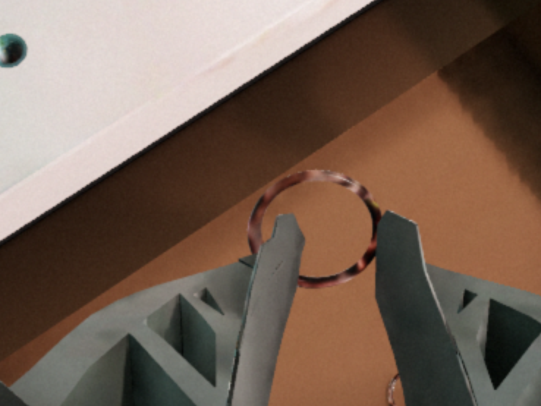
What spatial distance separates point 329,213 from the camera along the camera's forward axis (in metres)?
0.351

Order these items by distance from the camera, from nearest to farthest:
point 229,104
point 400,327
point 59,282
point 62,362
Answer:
1. point 62,362
2. point 400,327
3. point 229,104
4. point 59,282

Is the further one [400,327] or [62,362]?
[400,327]

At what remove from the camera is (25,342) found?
0.250 m

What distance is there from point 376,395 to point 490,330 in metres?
0.236

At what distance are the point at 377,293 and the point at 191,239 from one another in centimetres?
22.0

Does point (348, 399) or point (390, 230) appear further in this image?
point (348, 399)

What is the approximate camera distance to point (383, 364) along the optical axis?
33.6 centimetres

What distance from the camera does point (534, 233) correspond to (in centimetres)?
34.8

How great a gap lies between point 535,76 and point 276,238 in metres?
0.277

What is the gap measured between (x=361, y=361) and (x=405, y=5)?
0.554 ft

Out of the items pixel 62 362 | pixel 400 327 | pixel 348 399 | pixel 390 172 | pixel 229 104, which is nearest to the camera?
pixel 62 362

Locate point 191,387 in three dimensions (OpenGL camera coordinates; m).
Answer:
(-0.007, -0.017, -0.082)

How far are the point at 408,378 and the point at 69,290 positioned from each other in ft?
0.452

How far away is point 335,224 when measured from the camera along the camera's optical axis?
0.350 meters

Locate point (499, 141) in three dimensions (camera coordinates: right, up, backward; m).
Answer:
(0.092, 0.025, -0.358)

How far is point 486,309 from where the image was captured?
99mm

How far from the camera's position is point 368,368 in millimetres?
335

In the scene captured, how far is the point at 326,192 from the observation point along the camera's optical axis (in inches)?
13.91

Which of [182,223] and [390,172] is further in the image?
[390,172]

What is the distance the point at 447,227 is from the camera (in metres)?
0.349

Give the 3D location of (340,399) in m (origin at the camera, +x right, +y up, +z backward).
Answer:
(0.026, -0.072, -0.333)

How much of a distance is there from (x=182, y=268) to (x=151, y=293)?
24.2 centimetres
